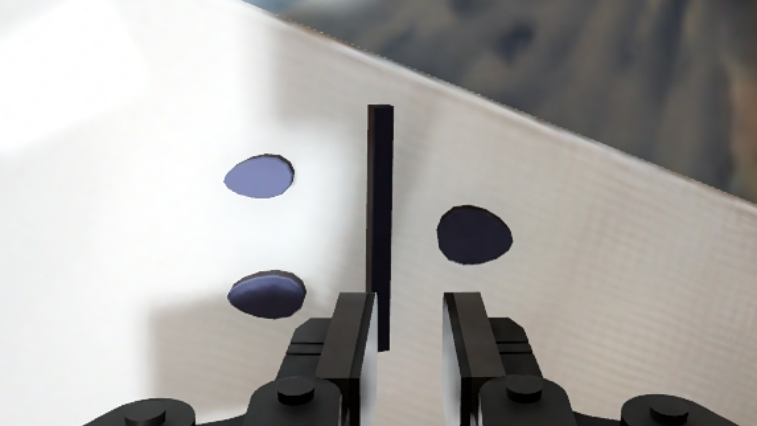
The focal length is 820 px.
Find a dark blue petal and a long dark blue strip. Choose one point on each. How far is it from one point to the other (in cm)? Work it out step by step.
Dark blue petal: pixel (267, 295), depth ≈ 16.9 cm
Long dark blue strip: pixel (382, 164), depth ≈ 16.5 cm
Offset across the image ≈ 3.6 cm
Depth offset = 16.9 - 16.5 = 0.4 cm
Distance = √(offset across the image² + depth offset²) = √(3.6² + 0.4²) = 3.6 cm
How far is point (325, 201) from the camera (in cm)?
17.1
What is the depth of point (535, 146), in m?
0.171
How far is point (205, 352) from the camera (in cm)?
17.5
